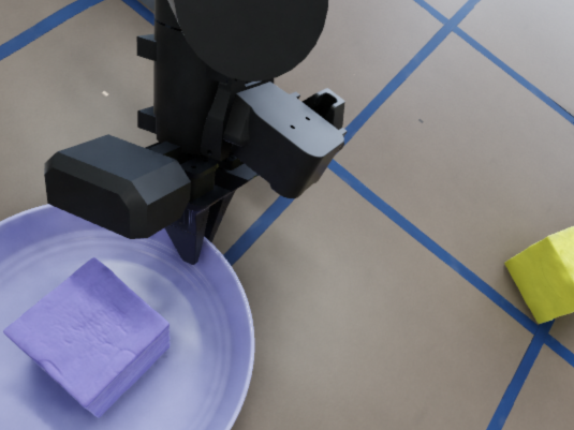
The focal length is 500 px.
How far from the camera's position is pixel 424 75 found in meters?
0.51

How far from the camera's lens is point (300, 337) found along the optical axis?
1.203ft

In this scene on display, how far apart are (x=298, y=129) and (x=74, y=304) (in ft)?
0.51

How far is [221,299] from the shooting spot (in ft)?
1.16

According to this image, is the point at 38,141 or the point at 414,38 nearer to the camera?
the point at 38,141

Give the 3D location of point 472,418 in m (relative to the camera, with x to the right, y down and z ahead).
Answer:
(0.141, 0.154, 0.364)

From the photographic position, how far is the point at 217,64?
19.7 cm

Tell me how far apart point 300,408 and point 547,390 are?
0.20m

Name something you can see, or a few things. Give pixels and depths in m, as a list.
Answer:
- purple block [92,323]: 0.280 m
- yellow block [557,272]: 0.377 m

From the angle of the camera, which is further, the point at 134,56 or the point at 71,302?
the point at 134,56

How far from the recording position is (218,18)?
0.621 ft

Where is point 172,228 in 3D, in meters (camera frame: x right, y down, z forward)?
(-0.075, 0.010, 0.338)

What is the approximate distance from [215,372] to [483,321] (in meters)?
0.22

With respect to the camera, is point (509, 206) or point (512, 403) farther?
point (509, 206)

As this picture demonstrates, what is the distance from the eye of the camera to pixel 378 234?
0.42 m

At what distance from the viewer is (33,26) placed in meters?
0.44

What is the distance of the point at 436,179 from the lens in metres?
0.46

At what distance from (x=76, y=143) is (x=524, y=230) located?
388 millimetres
